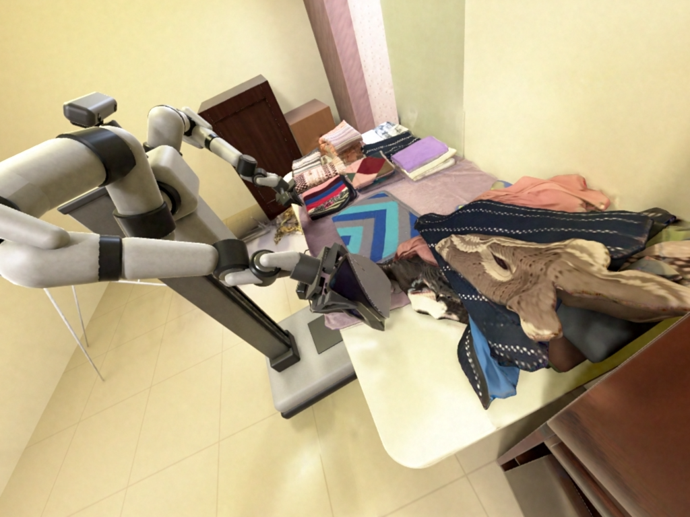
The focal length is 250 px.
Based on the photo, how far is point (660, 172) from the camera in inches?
20.28

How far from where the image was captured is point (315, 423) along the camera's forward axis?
4.095 ft

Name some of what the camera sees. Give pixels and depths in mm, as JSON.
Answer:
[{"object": "folded purple cloth", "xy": [418, 159], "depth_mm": 1054}, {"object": "black iron", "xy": [354, 282], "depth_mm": 470}, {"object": "multicolour striped pouch", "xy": [333, 191], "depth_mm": 1174}]

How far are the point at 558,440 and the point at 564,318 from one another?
202mm

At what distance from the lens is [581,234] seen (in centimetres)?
48.0

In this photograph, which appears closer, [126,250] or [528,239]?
[126,250]

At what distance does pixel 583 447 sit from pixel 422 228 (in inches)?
20.31

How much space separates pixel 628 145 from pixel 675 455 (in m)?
0.622

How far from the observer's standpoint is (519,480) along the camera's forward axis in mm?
712

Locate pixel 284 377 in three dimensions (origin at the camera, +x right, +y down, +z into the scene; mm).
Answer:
(-296, 585, 1241)

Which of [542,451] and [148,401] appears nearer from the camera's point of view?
[542,451]

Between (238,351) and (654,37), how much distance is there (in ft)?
6.639

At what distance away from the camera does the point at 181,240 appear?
682 mm

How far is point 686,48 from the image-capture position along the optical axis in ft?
1.364

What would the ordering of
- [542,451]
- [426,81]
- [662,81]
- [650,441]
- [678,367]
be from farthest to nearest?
1. [426,81]
2. [542,451]
3. [662,81]
4. [650,441]
5. [678,367]

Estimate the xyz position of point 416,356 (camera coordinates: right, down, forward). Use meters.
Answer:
(0.170, 0.235, 0.605)

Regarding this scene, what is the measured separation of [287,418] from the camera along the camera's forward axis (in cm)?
122.5

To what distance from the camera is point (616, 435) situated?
0.271 meters
